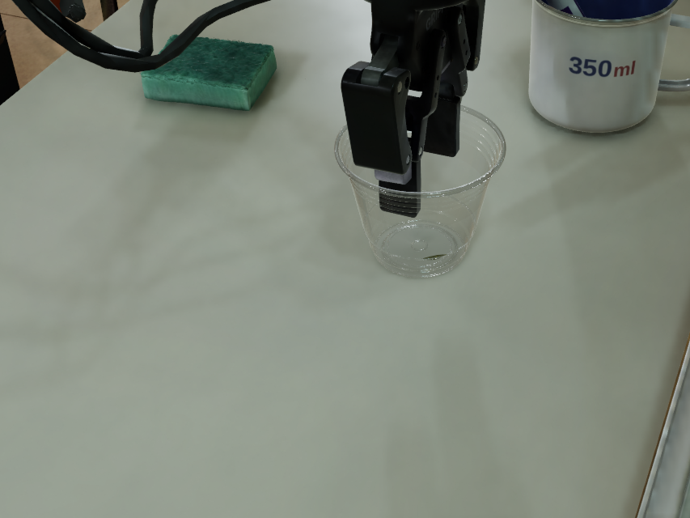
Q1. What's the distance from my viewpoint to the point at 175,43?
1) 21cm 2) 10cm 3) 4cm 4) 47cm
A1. 4) 47cm

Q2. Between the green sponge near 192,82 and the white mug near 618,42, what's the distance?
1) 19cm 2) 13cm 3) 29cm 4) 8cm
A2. 3) 29cm

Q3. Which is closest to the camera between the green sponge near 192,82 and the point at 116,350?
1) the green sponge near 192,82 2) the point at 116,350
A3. 2) the point at 116,350

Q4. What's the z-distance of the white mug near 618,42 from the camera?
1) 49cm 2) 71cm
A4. 2) 71cm

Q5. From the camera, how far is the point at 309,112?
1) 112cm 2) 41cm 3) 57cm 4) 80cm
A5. 4) 80cm

